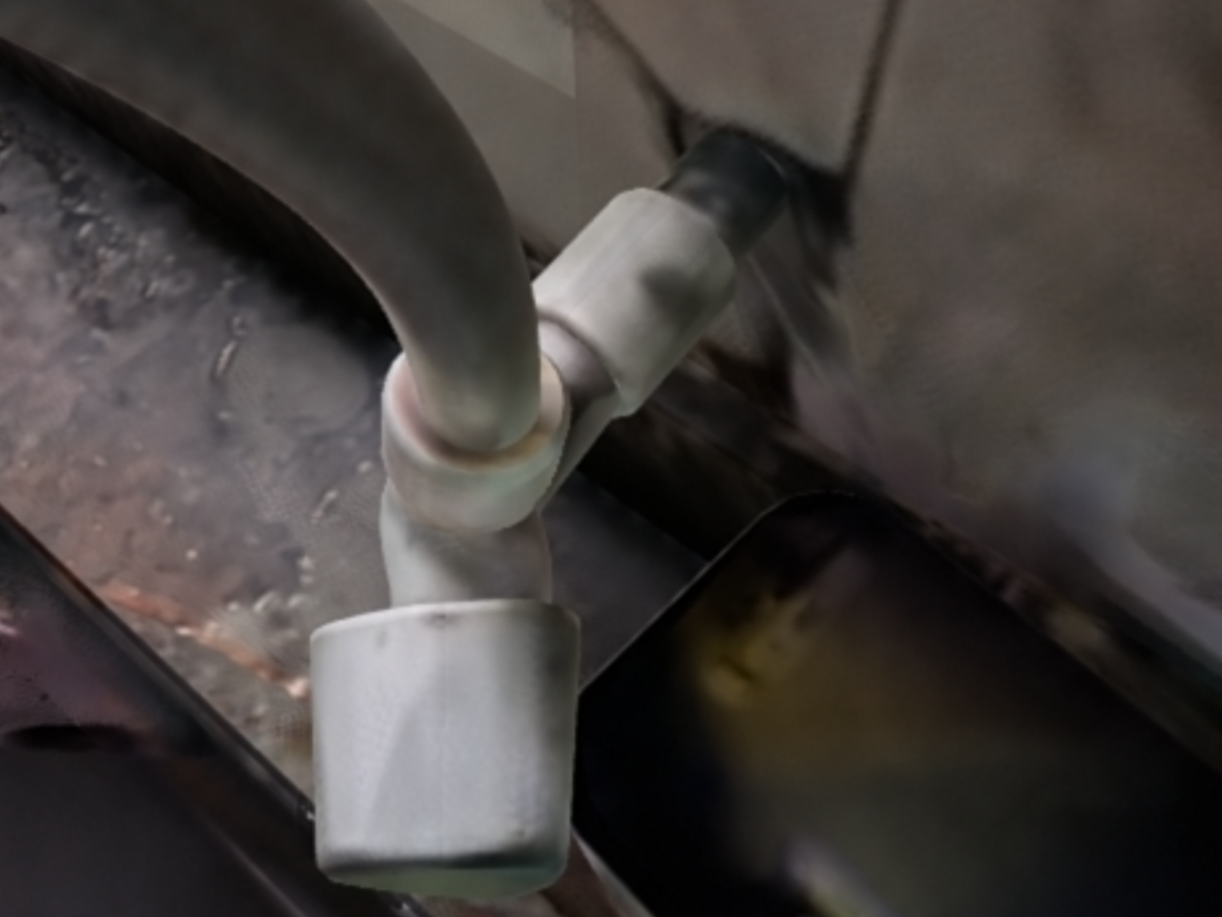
### Could you tell me the width of the white pipe fitting, in centimeters? Answer in a sentence.
The width across the white pipe fitting works out to 4.1 centimetres.

### Depth to the white pipe fitting, please. Report lengths in centimeters. Answer in a sentence.
The white pipe fitting lies at roughly 17.4 centimetres from the camera.

